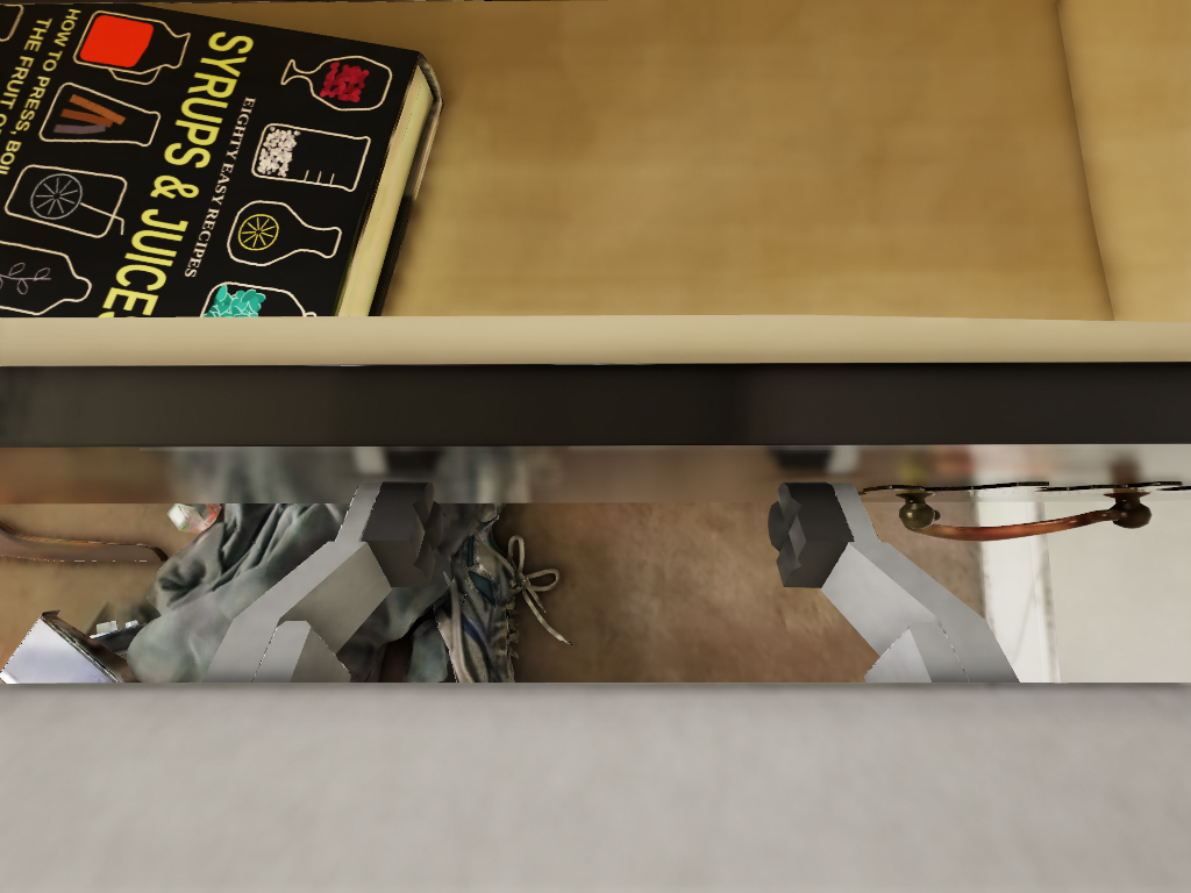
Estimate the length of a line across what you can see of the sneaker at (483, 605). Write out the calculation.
Real size ~ 16.0 cm
Edges: (436, 621), (559, 581)
Size in the image = sqrt((559 - 436)**2 + (621 - 581)**2) = 129 px
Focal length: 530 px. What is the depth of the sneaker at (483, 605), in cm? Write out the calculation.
Depth = focal length * real size / size in the image = 530 * 16.0 / 129 = 65.7 cm
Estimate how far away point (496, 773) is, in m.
0.067
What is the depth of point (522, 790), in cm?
6.6
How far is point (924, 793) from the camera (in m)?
0.065
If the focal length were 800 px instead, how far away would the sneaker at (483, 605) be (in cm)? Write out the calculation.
Depth = focal length * real size / size in the image = 800 * 16.0 / 129 = 99.2 cm
